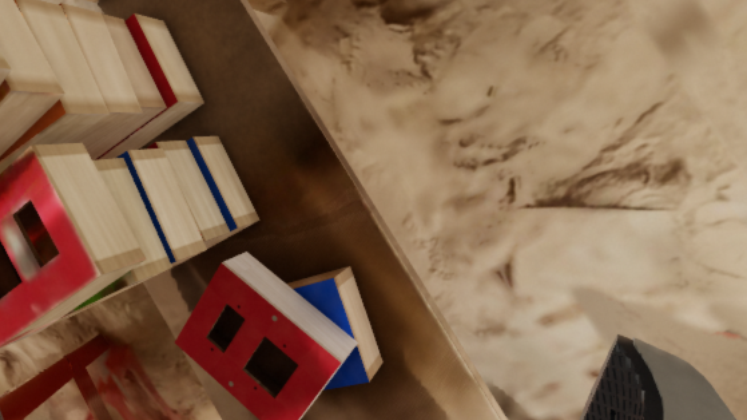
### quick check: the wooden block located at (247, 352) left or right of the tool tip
left

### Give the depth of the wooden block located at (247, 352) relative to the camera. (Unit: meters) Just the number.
0.403

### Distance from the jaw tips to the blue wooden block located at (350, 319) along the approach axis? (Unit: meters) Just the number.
0.211

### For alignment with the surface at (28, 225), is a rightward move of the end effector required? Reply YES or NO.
NO.

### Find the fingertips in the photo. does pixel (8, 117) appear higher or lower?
Higher.

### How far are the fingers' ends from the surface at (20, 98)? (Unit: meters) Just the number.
0.261

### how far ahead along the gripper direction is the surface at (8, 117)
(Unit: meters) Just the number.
0.211

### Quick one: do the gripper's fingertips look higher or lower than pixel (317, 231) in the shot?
Lower.

